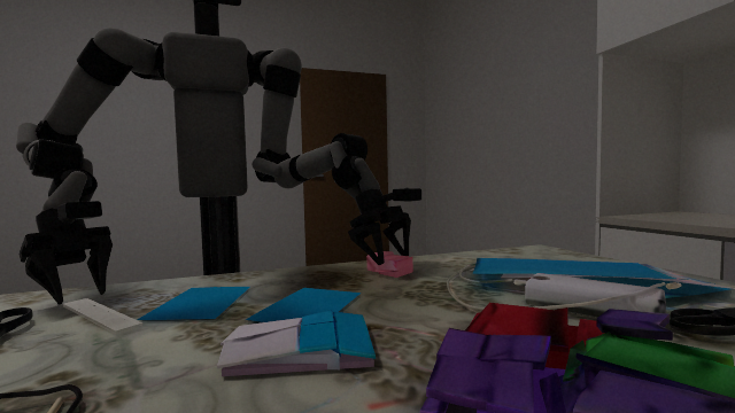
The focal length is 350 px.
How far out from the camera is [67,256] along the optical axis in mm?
559

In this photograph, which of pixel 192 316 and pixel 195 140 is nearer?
pixel 192 316

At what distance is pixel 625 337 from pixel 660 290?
0.21 metres

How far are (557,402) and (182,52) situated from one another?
3.263ft

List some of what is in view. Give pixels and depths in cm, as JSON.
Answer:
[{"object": "blue paper sheet", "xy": [192, 297], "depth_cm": 55.8}, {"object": "black power cord", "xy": [5, 395], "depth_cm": 28.5}]

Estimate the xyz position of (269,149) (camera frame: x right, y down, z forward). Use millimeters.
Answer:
(-253, -147, 906)

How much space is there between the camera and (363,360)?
33.8cm

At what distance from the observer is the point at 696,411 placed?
0.624 feet

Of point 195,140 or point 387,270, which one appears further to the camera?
point 195,140

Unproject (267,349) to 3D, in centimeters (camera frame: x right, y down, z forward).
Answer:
(-9.7, 13.8, 34.1)

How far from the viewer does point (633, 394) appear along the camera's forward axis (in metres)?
0.21

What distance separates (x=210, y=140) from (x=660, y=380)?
95.9cm

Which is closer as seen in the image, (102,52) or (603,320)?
(603,320)

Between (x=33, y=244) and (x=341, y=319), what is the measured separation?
0.48 m

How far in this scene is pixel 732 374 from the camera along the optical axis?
24.1cm

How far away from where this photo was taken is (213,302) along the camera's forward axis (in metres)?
0.53

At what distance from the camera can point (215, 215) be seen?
1.05 metres

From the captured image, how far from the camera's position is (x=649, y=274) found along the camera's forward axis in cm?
57.5
